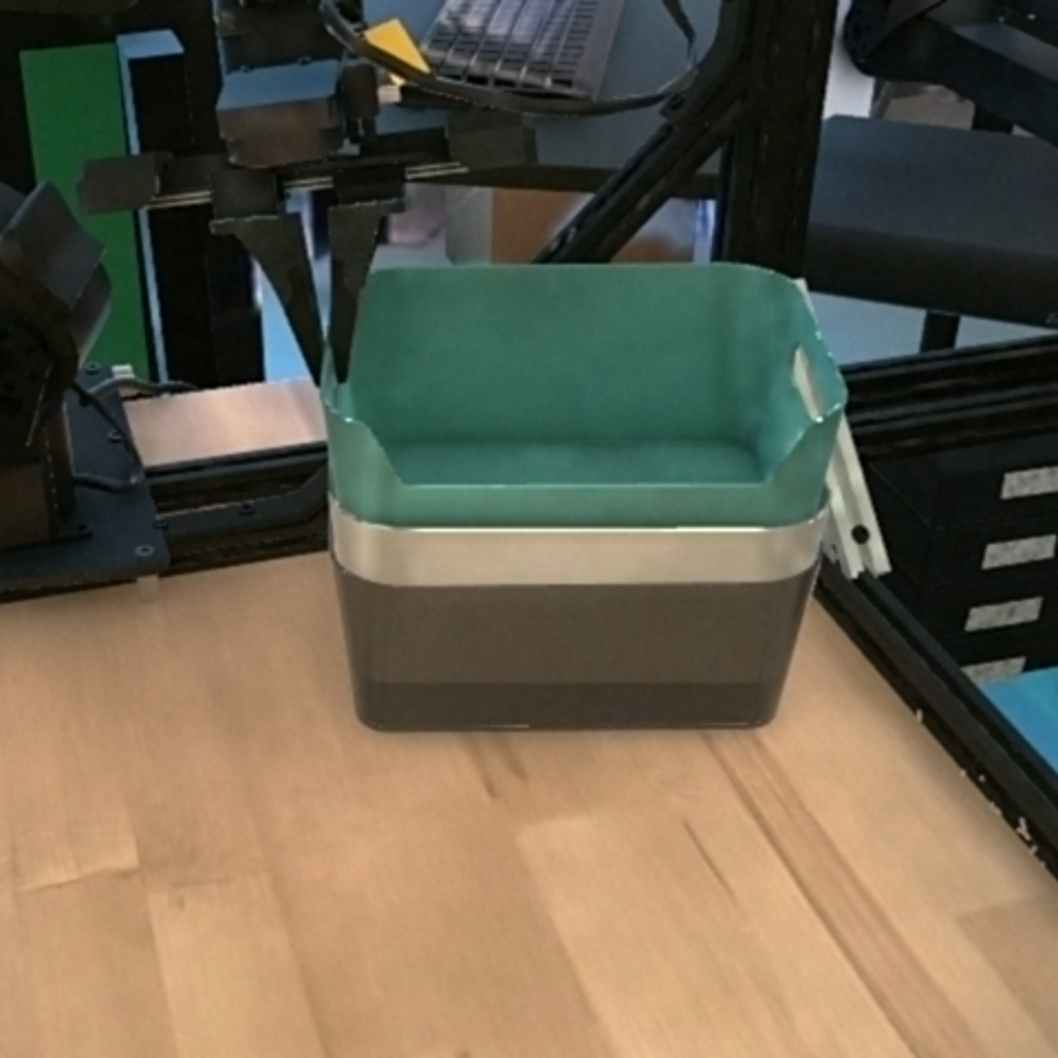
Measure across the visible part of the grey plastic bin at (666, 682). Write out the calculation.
Real span ≈ 18.2 cm
Edge pixels: (341, 624), (797, 644)
Span in the image = sqrt((797 - 341)^2 + (644 - 624)^2) = 456 px
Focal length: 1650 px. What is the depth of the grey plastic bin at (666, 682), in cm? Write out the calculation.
Distance = focal length * real span / span in the image = 1650 * 18.2 / 456 = 65.9 cm
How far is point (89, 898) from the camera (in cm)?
61.5
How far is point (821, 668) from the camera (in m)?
0.722
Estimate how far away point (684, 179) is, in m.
0.748
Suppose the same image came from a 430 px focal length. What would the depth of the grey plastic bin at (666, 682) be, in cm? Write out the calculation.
Distance = focal length * real span / span in the image = 430 * 18.2 / 456 = 17.2 cm
